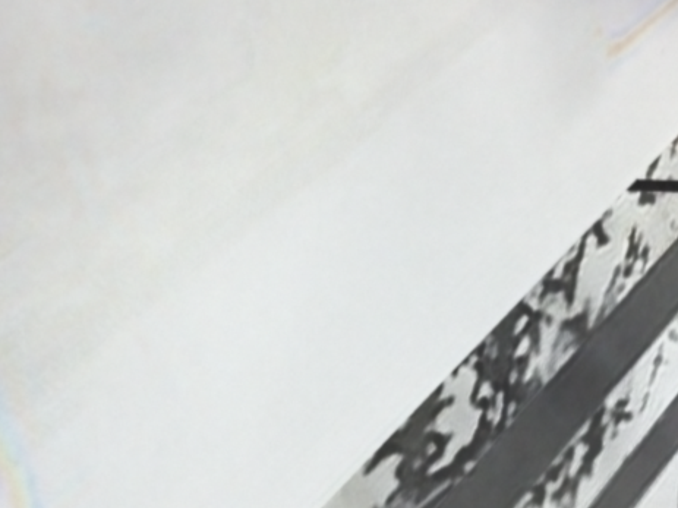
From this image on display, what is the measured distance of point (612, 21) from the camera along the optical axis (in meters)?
0.524

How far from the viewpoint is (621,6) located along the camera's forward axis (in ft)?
1.725

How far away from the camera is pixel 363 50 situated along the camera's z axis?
0.385 meters

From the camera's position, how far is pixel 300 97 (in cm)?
36.8

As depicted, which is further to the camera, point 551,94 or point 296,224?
point 551,94

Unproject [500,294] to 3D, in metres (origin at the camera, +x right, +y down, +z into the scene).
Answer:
(0.077, 0.020, 0.537)

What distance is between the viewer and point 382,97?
1.325 feet

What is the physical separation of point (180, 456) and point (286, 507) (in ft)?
0.271

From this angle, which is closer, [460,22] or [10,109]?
[10,109]

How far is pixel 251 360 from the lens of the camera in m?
0.399

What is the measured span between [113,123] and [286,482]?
193 millimetres

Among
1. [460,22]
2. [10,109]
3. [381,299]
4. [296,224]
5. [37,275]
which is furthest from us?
[381,299]

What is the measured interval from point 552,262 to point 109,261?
11.87 inches

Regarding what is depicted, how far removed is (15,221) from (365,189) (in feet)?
0.512

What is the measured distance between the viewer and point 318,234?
40.3cm

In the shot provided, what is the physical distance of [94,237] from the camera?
31.8 centimetres

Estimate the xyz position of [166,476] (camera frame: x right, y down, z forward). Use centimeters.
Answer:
(-6.0, 7.8, 38.4)

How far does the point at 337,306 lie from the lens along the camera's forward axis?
430 millimetres

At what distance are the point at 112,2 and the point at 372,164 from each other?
14.4cm

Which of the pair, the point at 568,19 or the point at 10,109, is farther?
the point at 568,19

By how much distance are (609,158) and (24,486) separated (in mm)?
361

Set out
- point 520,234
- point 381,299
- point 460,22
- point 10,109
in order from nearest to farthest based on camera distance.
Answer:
point 10,109 → point 460,22 → point 381,299 → point 520,234

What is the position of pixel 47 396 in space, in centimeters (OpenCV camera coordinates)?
(-8.6, 4.2, 32.6)
